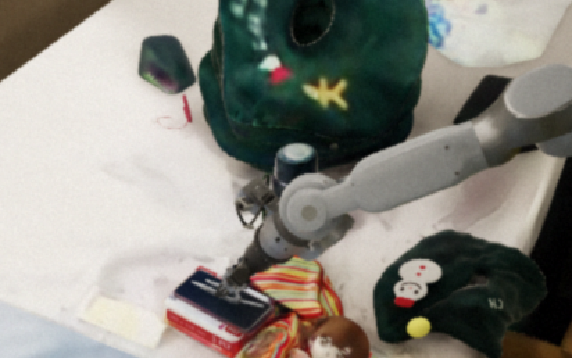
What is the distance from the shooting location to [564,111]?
115.7cm

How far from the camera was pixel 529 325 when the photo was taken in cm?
254.3

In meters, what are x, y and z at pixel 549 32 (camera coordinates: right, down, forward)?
(0.691, -0.385, 2.415)

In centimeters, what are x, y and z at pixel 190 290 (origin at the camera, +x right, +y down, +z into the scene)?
(-15.9, 18.7, 154.7)

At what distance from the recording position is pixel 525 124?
1.173 meters

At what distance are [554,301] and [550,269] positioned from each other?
131mm

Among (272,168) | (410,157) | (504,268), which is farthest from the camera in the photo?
(272,168)

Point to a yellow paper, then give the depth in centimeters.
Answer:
(135,317), 158.1 centimeters

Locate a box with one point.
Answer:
(232, 339)

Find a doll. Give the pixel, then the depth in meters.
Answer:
(335, 347), 1.460 meters

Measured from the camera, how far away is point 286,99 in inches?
70.86

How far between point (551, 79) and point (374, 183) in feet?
0.872

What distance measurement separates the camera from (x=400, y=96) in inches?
72.00

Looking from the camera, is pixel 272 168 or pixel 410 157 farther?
pixel 272 168

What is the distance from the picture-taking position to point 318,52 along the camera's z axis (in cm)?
188.8

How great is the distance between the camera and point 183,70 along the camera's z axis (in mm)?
2156

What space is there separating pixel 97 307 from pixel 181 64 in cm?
75.4

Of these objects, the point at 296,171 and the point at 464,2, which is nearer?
the point at 296,171

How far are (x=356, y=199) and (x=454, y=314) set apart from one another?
423mm

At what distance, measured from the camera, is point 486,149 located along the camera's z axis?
1.213 m
